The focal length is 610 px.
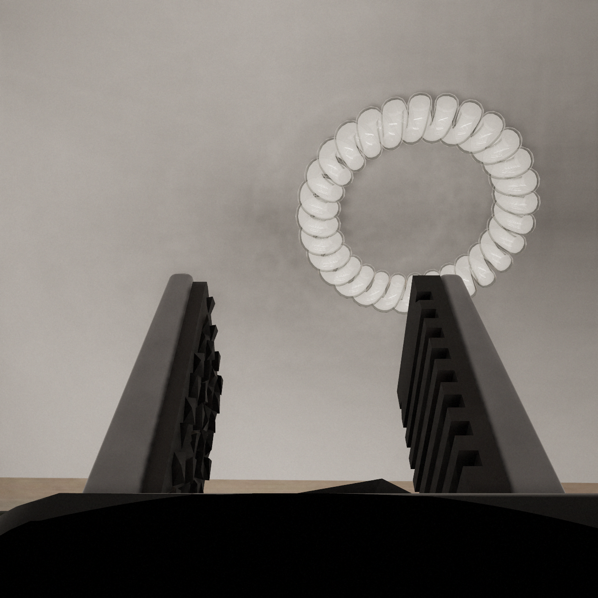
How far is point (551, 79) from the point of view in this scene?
118mm

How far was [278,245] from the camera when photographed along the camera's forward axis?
0.141 metres

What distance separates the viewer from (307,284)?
0.485 feet

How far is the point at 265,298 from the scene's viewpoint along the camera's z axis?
0.493ft

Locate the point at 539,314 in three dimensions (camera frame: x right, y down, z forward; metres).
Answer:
(0.061, 0.004, 0.153)

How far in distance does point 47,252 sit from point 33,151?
2.5 centimetres

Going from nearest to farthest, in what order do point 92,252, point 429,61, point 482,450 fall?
point 482,450, point 429,61, point 92,252

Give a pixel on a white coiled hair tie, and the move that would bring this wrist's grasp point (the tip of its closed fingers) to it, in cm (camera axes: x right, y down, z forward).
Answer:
[518,210], offset (4.2, -2.4, 2.8)

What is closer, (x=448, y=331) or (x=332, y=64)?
(x=448, y=331)

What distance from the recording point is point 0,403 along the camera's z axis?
0.173 m

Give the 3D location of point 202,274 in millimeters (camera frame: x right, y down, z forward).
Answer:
(-23, -6, 146)

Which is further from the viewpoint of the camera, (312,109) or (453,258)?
(453,258)

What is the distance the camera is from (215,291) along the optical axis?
14.9 centimetres

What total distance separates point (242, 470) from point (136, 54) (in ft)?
0.413

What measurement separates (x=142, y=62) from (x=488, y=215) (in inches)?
3.15

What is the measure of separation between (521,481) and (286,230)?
3.51 inches

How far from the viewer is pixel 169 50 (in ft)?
0.379

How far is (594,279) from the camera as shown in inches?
5.76
